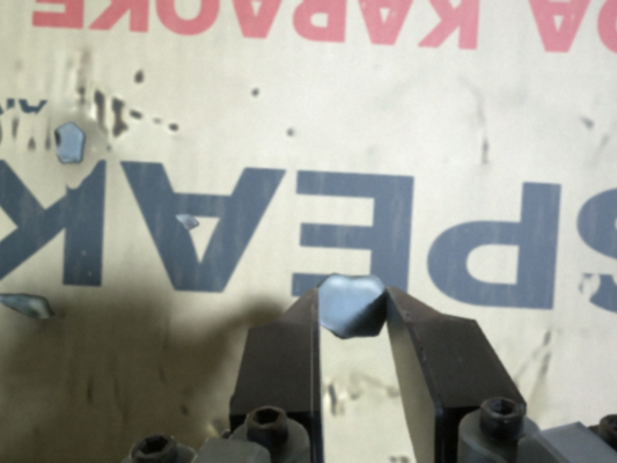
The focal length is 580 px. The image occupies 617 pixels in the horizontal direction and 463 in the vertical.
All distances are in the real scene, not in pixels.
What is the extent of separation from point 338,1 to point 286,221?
83 mm

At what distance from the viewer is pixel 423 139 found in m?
0.21

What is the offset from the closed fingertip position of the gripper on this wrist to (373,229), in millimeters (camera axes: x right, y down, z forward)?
(14, -16, 77)

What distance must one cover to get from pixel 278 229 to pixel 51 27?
0.11m

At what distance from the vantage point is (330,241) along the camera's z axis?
0.712ft

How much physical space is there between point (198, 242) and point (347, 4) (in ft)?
0.34

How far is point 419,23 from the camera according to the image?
213 millimetres

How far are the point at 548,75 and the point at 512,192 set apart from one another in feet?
0.15

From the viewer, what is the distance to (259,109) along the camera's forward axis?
0.22 meters

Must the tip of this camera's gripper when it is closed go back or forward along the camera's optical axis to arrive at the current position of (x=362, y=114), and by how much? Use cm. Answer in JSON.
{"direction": "forward", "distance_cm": 7.6}

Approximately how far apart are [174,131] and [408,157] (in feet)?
0.28

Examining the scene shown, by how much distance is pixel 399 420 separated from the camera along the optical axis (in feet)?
0.72

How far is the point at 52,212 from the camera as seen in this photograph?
0.22m

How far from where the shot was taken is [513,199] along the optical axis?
0.21 metres

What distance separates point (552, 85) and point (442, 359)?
0.522 ft

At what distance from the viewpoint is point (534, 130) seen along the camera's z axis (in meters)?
0.21

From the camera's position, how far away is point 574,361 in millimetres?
217

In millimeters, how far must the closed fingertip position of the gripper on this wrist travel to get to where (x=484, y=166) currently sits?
102

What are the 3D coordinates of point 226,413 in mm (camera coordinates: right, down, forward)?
(-31, 68, 220)

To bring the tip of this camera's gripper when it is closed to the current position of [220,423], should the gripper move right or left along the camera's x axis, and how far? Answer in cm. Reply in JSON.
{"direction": "left", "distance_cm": 4.3}

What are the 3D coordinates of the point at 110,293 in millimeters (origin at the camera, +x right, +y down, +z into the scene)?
(-73, 23, 219)

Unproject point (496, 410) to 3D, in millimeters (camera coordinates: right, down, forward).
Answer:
(23, 22, 72)
